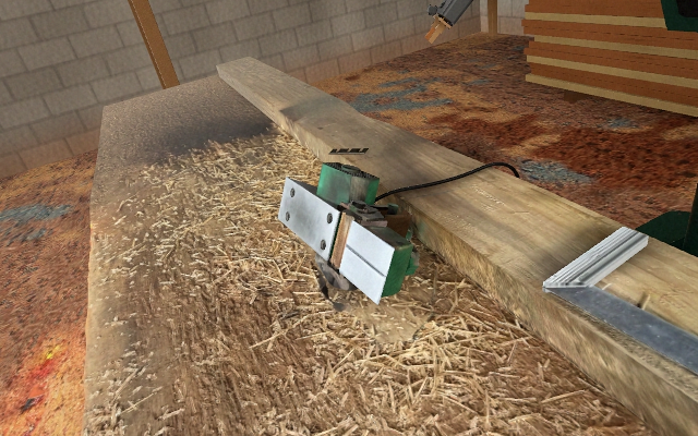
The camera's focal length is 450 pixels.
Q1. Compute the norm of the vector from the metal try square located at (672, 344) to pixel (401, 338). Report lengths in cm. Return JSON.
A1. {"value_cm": 28.7}

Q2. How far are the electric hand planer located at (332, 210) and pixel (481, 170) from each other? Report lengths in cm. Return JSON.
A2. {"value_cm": 29.6}

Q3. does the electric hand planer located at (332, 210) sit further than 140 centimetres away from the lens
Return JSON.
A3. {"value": false}

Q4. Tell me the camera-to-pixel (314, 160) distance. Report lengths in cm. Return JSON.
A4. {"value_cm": 113.4}

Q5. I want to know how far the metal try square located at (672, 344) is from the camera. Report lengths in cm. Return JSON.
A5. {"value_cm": 41.7}

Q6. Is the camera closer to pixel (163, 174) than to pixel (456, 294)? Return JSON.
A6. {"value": false}

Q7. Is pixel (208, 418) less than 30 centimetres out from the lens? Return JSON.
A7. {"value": false}

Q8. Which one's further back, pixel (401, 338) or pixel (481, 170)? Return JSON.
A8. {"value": "pixel (481, 170)"}

